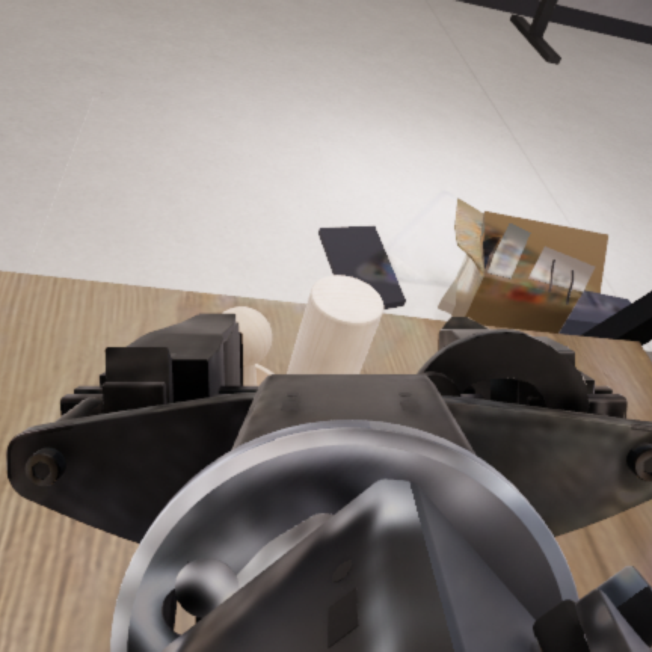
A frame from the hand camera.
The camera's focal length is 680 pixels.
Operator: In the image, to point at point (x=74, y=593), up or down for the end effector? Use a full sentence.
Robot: Aiming the end effector at point (x=74, y=593) requires, in the camera image, a move down.
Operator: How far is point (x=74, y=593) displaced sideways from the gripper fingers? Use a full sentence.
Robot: With respect to the gripper tips, the lateral displacement of point (x=74, y=593) is 9.4 centimetres to the left.
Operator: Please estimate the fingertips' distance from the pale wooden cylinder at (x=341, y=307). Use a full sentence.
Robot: The distance separating the pale wooden cylinder at (x=341, y=307) from the fingertips is 8.8 centimetres.
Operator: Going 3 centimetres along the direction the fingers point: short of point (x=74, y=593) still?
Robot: yes
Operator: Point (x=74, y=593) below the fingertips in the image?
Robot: Yes.
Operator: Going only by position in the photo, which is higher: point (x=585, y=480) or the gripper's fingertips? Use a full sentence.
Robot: The gripper's fingertips are higher in the photo.
